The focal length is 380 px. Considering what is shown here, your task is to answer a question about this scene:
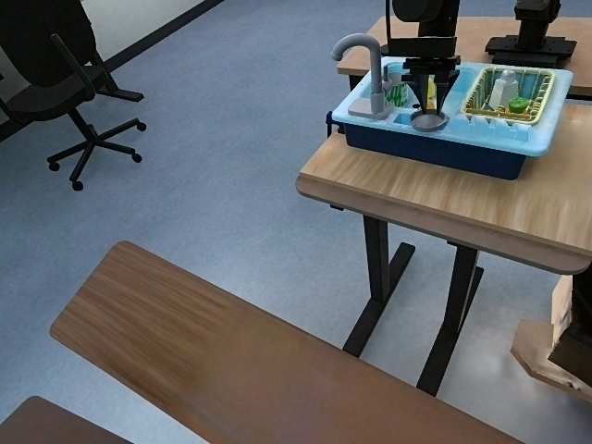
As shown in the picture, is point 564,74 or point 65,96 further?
point 65,96

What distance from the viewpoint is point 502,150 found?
0.63 metres

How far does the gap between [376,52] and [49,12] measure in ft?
5.87

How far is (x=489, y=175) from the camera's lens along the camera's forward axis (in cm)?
69.3

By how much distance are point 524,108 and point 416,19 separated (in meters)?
0.28

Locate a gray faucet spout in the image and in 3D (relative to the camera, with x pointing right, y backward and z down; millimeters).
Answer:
(377, 68), at (149, -681, -277)

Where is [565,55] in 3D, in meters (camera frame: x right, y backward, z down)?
(0.659, -0.919, -0.405)

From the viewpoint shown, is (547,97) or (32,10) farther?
(32,10)

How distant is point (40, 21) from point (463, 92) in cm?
186.0

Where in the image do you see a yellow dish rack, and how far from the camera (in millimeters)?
(469, 101), 721 millimeters

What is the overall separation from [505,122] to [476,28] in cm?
71.0

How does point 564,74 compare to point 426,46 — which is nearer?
point 426,46

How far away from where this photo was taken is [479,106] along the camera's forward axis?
0.78m

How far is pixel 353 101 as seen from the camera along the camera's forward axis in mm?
789

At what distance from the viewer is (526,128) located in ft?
2.02

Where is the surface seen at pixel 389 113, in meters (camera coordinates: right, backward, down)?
(0.186, -0.746, -0.215)

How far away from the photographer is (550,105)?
26.43 inches

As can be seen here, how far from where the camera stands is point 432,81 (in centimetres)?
84.0

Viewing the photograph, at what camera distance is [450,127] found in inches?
26.80
